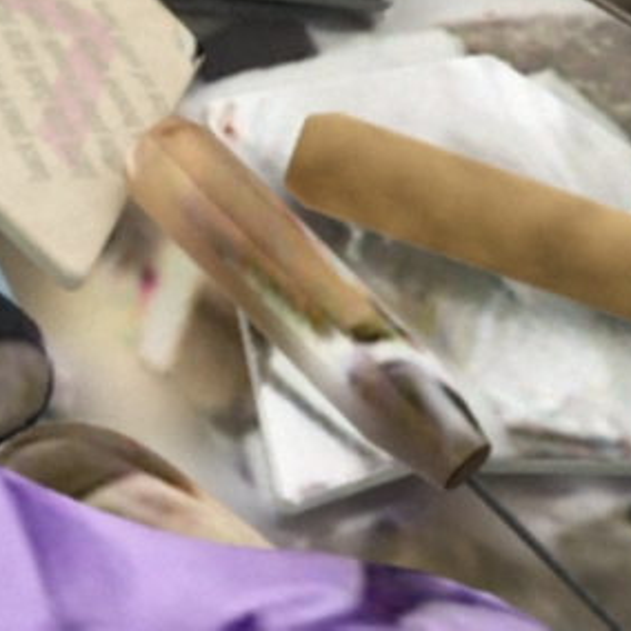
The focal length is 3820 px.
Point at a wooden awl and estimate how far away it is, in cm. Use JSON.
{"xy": [258, 227], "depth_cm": 76.3}
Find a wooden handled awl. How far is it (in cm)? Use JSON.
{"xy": [547, 234], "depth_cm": 76.9}
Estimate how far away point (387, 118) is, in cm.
80.5
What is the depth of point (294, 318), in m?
0.756
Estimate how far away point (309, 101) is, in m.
0.806
